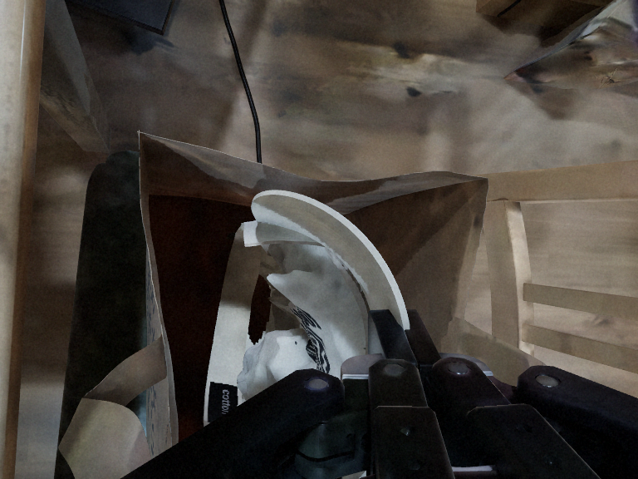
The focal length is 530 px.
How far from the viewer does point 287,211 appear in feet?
0.672

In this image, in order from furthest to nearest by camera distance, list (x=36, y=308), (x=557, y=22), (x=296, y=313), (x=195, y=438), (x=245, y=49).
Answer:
(x=557, y=22)
(x=245, y=49)
(x=36, y=308)
(x=296, y=313)
(x=195, y=438)

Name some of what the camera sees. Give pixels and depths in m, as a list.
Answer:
- chair (503, 249): 0.590 m

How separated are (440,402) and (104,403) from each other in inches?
5.04

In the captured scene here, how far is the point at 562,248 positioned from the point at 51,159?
1.100 m

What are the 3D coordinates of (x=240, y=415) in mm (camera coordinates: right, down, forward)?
(-15, 35, 104)

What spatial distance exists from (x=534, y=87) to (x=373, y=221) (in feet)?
3.039

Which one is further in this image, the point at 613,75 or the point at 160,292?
the point at 613,75

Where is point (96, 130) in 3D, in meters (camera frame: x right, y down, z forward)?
(-0.322, -0.157, 0.767)

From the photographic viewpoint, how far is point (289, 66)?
108.1cm

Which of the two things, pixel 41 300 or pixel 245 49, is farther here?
pixel 245 49

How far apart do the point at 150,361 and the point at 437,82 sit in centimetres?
105.4

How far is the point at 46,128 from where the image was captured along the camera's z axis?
985 millimetres

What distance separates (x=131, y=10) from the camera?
36.65 inches

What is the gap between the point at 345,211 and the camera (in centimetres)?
53.3

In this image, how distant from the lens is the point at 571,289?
512 mm

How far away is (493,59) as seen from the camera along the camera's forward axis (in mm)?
1177

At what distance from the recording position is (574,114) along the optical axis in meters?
1.223
